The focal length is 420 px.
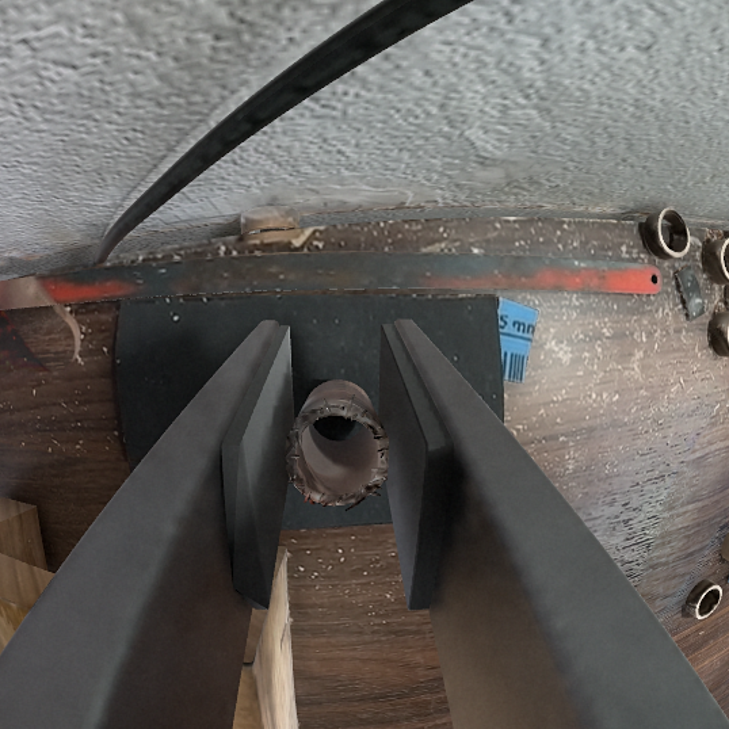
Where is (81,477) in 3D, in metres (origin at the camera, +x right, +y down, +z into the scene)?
(-0.107, 0.044, 0.133)

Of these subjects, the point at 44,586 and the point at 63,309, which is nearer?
the point at 44,586

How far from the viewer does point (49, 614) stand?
1.8cm

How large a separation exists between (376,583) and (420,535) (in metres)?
0.113

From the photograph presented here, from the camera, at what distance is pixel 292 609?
0.141 m

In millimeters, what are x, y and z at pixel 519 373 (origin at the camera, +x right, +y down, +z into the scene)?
(53, 3, 138)

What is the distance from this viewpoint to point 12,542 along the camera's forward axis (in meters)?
0.112

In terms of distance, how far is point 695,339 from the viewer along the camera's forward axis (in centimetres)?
14.6

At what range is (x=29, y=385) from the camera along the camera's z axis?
13.0cm

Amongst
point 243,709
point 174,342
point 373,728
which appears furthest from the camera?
point 373,728

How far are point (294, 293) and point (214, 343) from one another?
3.0 cm

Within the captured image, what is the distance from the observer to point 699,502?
0.498ft

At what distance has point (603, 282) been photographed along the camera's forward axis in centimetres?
13.8

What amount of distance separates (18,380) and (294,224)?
126mm

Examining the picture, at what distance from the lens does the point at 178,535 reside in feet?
0.096

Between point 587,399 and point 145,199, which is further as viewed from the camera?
point 587,399

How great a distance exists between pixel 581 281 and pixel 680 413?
0.079 meters
